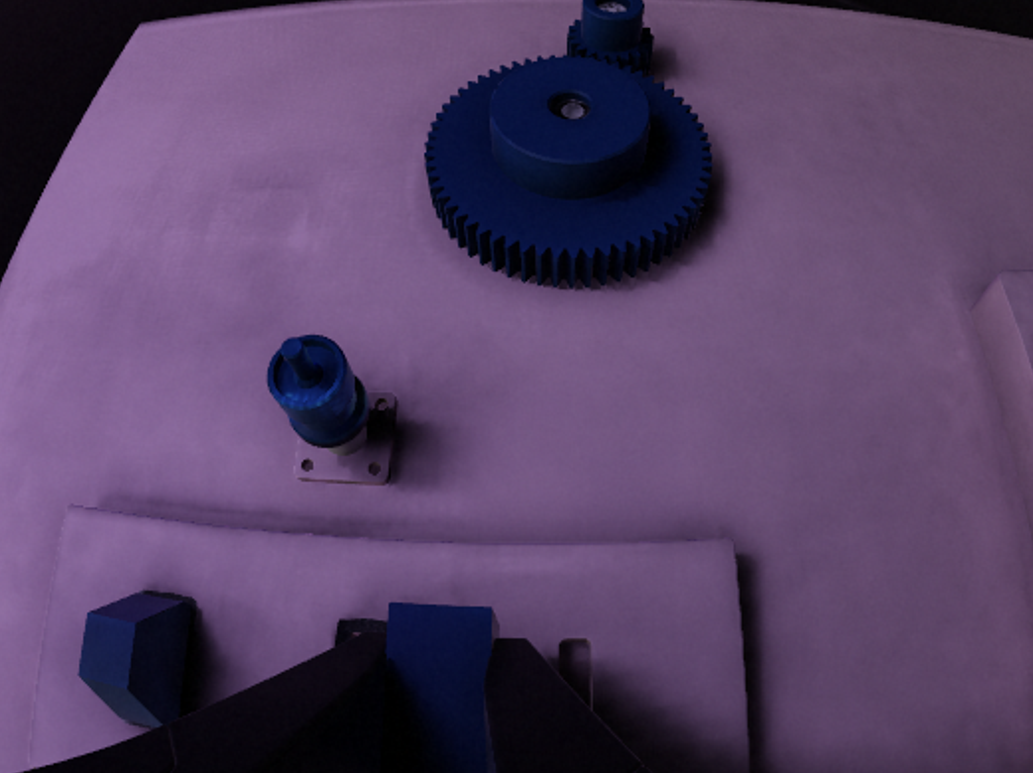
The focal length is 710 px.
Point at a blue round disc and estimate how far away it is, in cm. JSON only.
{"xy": [494, 149], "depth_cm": 14.4}
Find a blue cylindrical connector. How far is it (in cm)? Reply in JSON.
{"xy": [314, 381], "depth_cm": 10.0}
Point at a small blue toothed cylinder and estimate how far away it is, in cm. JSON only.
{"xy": [619, 32], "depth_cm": 16.2}
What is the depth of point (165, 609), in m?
0.087
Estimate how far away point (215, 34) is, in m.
0.194
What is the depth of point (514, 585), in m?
0.100
